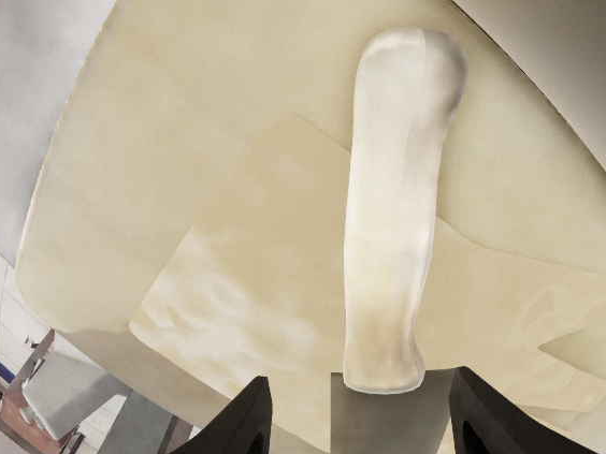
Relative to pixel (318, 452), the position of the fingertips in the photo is higher.
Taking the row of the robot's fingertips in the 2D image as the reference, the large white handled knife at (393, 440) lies below it.
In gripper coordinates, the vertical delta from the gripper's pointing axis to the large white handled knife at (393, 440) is 3.4 inches down.
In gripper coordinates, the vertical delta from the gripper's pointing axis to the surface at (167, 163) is 2.0 inches up.
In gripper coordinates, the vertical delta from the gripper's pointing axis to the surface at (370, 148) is 2.4 inches up.
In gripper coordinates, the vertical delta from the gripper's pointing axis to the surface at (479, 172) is 1.9 inches up.
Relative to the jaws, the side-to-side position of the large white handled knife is 0.7 inches right.
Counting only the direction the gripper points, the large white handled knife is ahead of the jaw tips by 1.6 inches.
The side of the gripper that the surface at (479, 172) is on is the right.
